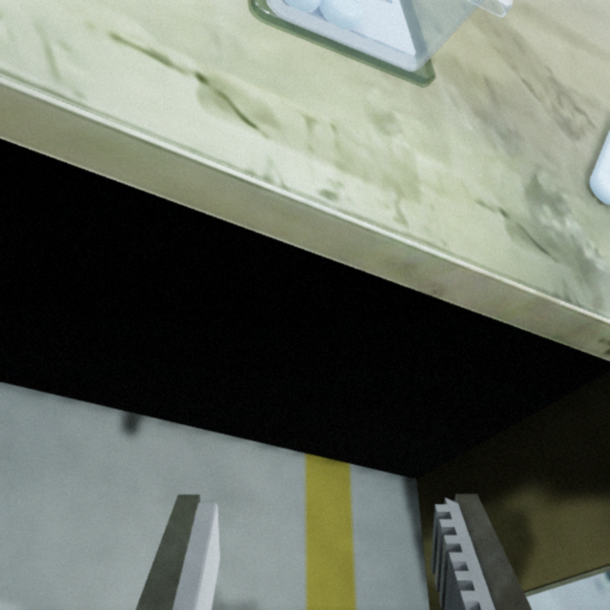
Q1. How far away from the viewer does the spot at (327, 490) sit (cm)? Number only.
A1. 116.2

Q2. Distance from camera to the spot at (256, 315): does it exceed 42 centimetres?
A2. Yep.

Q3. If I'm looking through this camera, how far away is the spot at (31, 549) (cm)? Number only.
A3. 89.5

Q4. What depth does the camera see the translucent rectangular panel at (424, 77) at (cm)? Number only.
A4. 39.7

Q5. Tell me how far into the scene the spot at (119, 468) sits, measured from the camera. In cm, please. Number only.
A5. 100.5

